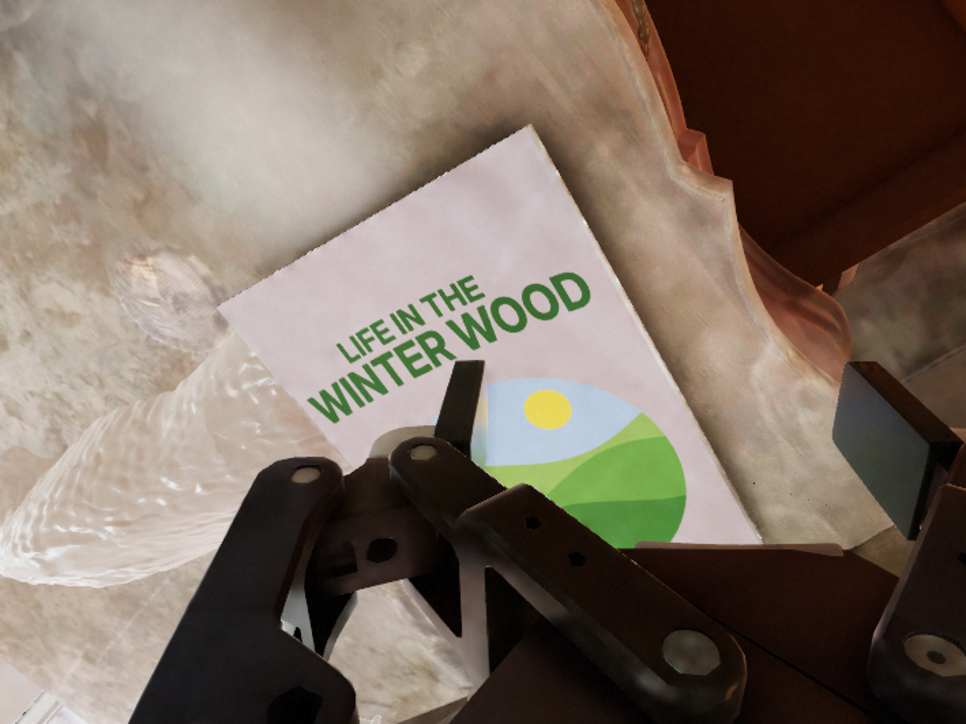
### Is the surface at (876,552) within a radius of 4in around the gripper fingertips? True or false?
False

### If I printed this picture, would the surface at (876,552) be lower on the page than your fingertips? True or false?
True

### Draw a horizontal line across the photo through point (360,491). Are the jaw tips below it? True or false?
False

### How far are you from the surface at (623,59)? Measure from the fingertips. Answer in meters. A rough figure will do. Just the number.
0.13

